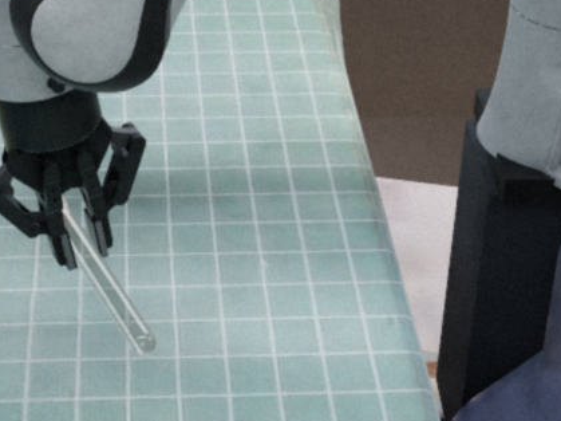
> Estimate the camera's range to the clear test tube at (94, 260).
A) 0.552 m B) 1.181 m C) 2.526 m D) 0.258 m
B
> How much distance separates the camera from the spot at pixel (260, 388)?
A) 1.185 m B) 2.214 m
A
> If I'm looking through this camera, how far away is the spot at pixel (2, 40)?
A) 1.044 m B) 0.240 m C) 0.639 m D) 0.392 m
A
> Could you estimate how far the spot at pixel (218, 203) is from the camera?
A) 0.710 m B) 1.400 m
B
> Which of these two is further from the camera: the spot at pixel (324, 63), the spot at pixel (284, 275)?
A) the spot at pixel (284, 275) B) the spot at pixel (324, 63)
B
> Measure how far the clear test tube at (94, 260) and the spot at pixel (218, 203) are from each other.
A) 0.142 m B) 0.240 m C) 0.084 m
B
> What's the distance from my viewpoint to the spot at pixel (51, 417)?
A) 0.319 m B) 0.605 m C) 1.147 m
C
